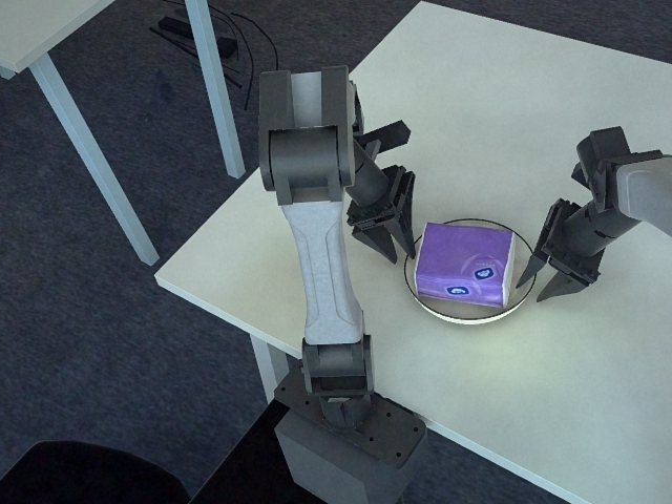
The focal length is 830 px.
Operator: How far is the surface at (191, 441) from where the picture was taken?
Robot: 1.95 metres
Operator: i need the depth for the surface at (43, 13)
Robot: 1.82 metres
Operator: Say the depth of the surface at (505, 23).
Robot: 1.57 metres
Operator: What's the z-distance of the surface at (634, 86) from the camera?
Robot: 1.41 metres
